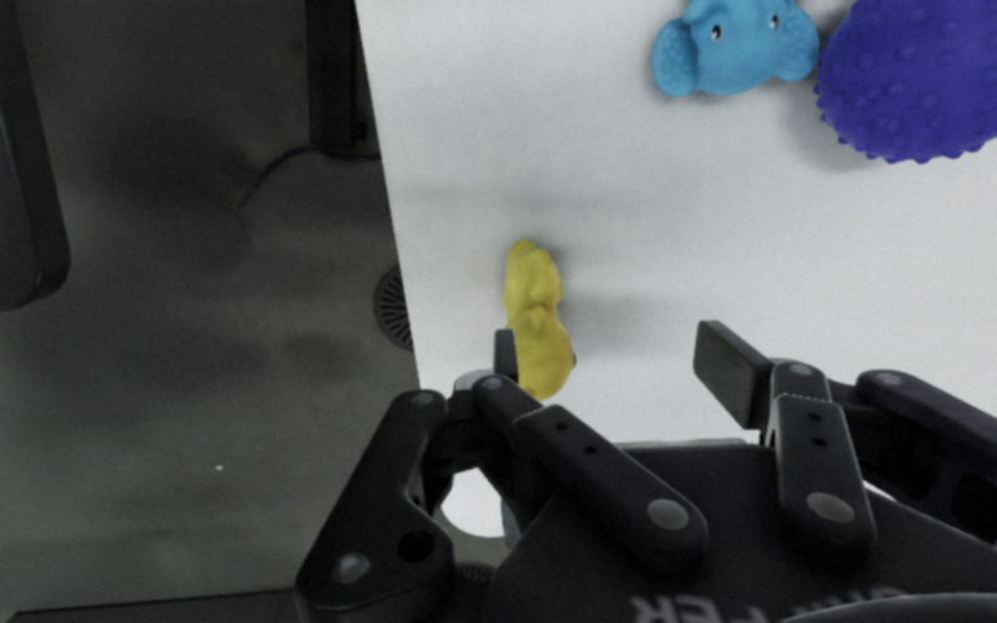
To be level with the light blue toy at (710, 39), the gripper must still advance 0.077 m.
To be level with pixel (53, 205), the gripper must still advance 0.007 m.
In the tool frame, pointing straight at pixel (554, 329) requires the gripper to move down.
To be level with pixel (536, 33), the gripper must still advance 0.104 m.
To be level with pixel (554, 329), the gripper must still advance 0.041 m.
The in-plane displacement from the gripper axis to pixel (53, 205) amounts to 0.196 m left and 0.050 m up.
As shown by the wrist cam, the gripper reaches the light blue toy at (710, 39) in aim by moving up.
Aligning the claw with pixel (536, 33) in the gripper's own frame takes 0.019 m left and 0.122 m up.
